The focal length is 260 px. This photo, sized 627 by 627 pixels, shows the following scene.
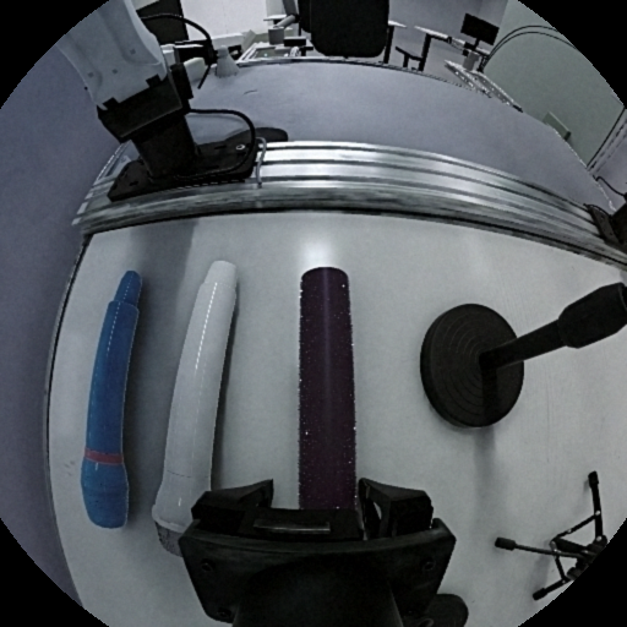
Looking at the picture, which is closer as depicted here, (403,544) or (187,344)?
(403,544)

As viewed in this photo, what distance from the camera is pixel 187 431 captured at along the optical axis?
14.3 centimetres

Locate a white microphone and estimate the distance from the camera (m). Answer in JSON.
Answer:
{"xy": [180, 472], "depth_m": 0.130}

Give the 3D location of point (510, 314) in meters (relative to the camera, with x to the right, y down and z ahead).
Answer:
(0.203, 0.001, 0.213)

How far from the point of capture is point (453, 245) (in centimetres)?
23.9

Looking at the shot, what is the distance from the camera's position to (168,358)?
0.197m

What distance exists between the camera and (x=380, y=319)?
0.211 m

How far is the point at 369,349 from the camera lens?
20.2 centimetres

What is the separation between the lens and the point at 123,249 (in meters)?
0.239

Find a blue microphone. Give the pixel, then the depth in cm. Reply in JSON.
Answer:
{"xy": [109, 470], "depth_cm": 13.0}

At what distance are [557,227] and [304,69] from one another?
24.06 inches

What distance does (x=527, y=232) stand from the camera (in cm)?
27.0

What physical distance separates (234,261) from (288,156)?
0.141 m

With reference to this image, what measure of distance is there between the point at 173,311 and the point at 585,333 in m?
0.295

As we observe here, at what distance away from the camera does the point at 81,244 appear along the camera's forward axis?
260mm

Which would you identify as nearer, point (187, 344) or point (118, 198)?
point (187, 344)

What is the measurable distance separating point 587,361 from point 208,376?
0.423 m

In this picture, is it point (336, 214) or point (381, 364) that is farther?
point (336, 214)

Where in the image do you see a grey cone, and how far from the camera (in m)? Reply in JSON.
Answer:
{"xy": [227, 67], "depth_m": 0.390}

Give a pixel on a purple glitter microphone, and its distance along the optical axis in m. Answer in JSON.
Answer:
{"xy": [332, 431], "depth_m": 0.141}

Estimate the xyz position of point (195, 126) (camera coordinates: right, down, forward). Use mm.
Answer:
(-195, -309, 316)
